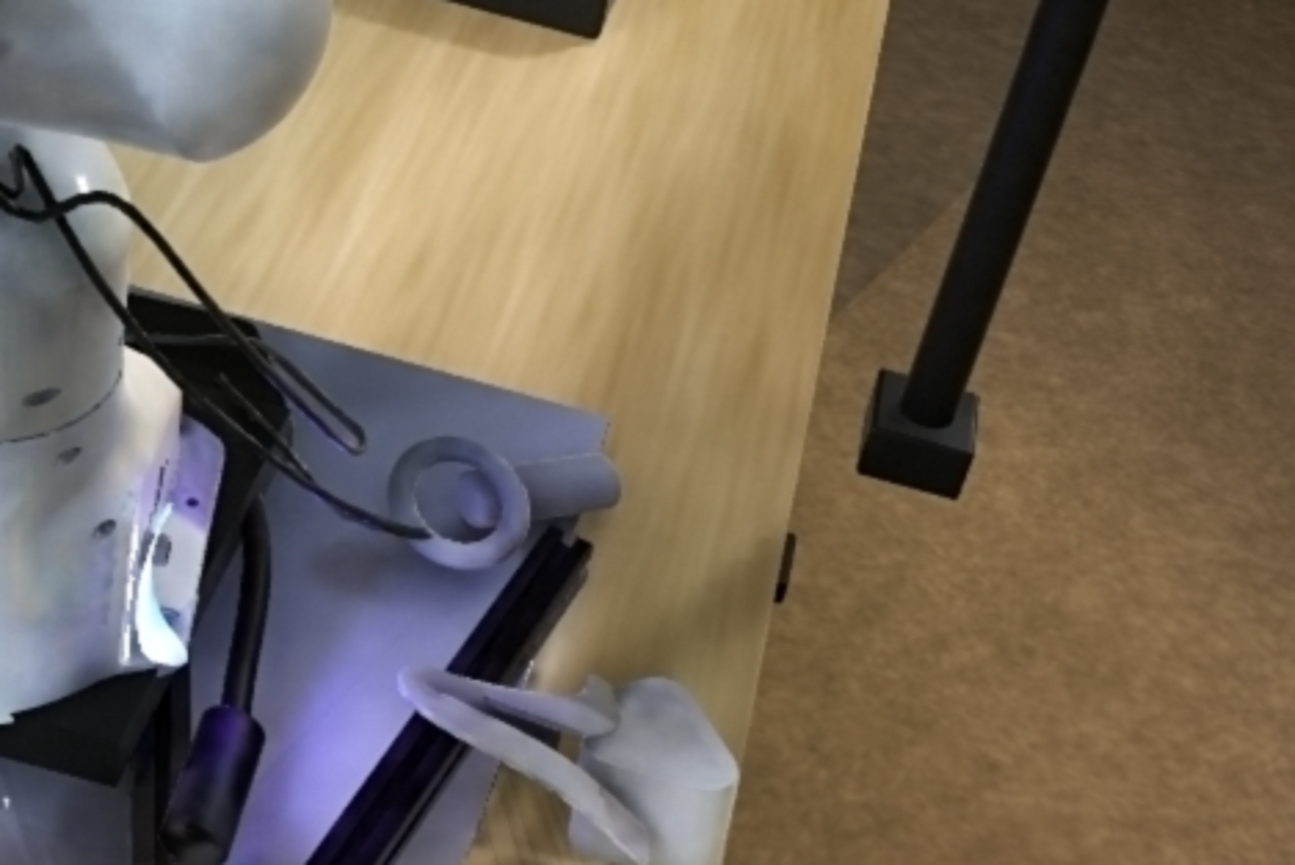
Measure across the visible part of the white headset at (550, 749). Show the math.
Physical span ≈ 13.3 cm
Endpoints: (434, 723), (734, 792)
Span in pixels = sqrt((734 - 434)^2 + (792 - 723)^2) = 308 px
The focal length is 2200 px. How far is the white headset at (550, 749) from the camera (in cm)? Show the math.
Depth = focal length * physical span / span in pixels = 2200 * 13.3 / 308 = 95.0 cm
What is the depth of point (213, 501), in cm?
103.2
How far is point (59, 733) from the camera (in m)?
0.914
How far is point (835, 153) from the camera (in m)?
1.518
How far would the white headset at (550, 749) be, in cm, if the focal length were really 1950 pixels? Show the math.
Depth = focal length * physical span / span in pixels = 1950 * 13.3 / 308 = 84.2 cm
